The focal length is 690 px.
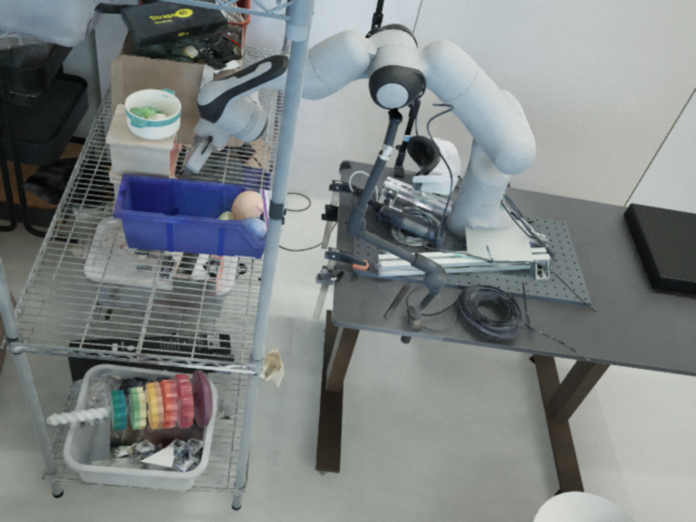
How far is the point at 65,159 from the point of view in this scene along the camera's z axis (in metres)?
2.340

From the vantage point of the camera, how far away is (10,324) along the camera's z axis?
1.376 metres

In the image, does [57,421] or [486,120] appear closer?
[486,120]

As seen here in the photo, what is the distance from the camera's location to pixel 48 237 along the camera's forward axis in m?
1.643

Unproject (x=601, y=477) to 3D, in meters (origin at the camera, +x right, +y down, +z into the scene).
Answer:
(0.833, 0.711, 2.265)

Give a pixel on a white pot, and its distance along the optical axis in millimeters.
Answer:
[168, 103], 1650 millimeters

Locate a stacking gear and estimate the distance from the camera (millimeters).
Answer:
(170,405), 1775 millimeters

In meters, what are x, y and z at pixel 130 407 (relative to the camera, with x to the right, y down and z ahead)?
(-0.564, 0.378, 1.780)

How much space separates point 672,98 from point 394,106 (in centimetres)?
169.4

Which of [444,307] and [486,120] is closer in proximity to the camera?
[486,120]

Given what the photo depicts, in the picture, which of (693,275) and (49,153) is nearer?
(693,275)

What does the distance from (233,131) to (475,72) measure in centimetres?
57.6

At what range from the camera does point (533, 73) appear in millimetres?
2587

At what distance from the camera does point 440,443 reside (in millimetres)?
2250

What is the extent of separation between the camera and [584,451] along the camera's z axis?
2323mm

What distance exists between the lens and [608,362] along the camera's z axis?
163.5 centimetres

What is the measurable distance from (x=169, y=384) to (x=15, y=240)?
112.8 centimetres

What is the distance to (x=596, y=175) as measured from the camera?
9.646 feet

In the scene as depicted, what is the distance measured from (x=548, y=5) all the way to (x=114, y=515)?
7.030 feet

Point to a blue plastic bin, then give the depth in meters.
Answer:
(140,209), 1.687 meters
